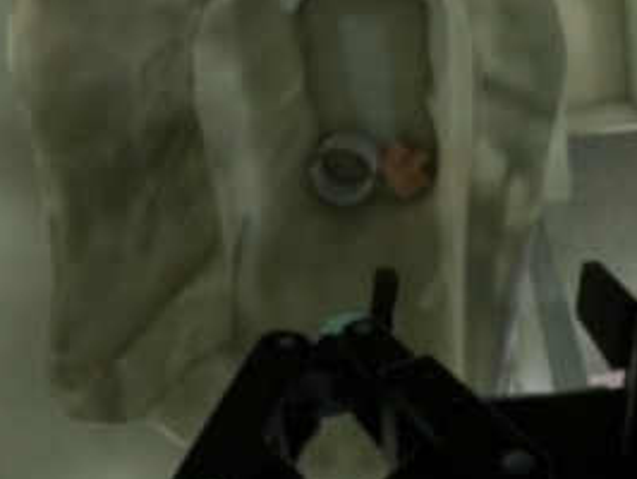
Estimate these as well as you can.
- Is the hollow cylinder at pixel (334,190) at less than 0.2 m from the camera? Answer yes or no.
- no
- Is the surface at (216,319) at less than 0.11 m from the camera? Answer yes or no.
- no
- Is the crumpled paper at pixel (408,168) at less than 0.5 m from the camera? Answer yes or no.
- yes
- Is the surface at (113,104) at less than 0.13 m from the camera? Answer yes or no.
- no
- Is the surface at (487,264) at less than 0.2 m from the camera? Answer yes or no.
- yes
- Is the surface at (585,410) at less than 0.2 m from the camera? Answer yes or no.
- yes
